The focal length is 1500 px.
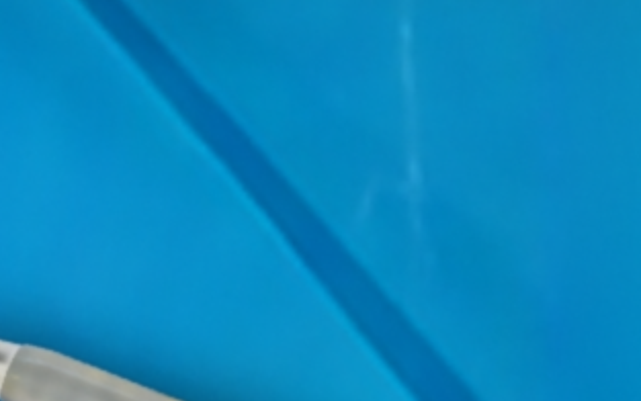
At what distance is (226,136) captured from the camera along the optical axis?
232 mm

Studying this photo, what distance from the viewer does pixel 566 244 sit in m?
0.230

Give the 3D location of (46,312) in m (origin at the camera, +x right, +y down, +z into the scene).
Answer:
(-0.041, 0.017, 0.223)

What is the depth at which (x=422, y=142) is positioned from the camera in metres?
0.234

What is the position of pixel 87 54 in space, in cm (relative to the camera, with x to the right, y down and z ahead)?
(-3.7, -2.3, 23.5)

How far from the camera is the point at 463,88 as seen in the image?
0.236 meters

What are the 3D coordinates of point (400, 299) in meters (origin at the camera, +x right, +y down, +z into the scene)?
(0.012, 0.015, 0.226)

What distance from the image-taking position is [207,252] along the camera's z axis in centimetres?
22.7

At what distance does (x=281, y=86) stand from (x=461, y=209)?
34mm

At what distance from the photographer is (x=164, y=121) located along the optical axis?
0.762ft

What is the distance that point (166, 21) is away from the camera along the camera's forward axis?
0.777ft

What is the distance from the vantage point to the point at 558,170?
0.233 metres

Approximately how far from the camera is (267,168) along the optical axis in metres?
0.231
